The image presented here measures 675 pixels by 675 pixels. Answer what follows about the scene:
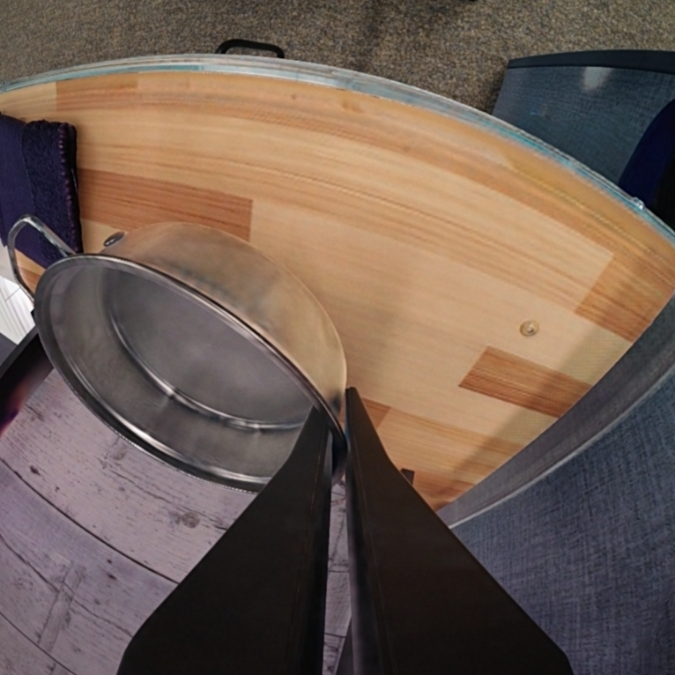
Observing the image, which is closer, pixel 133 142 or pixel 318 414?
pixel 318 414

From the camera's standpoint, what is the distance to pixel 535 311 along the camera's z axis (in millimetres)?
115

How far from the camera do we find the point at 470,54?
15.09 inches

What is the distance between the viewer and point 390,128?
0.087 metres

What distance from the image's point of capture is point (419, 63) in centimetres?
41.7

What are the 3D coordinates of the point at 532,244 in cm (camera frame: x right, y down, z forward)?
(6.6, -3.1, 9.9)

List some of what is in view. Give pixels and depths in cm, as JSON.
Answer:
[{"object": "silver metal pot", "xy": [217, 363], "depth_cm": 10.6}]

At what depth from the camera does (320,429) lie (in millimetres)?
67

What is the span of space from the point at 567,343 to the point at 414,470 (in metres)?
0.135

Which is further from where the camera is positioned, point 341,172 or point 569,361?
point 569,361

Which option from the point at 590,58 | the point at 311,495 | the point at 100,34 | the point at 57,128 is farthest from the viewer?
the point at 100,34

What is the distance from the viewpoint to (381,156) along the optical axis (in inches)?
3.70

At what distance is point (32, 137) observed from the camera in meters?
0.093

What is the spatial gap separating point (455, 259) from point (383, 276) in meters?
0.027

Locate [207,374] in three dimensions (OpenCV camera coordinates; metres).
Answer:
(-0.045, 0.013, 0.112)

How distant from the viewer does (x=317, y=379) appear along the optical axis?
0.223ft

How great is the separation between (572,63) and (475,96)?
26.6cm

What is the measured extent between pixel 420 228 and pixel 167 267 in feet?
0.267
